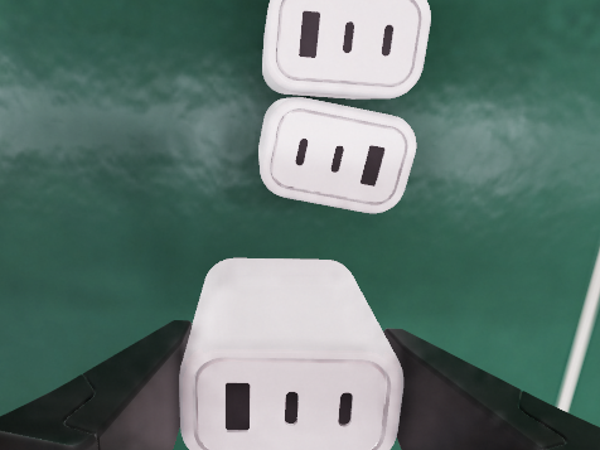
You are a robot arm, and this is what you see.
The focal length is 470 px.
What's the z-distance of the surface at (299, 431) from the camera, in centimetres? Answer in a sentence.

The surface at (299, 431) lies at roughly 9.3 cm from the camera.

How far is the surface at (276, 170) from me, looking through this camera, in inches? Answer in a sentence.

Relative to the camera, the surface at (276, 170) sits at a depth of 5.5 in.

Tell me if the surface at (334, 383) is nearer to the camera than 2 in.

no

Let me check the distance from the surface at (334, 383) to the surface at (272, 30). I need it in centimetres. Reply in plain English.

Straight-line distance, the surface at (334, 383) to the surface at (272, 30): 9.3 cm.

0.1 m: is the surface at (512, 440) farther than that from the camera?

no

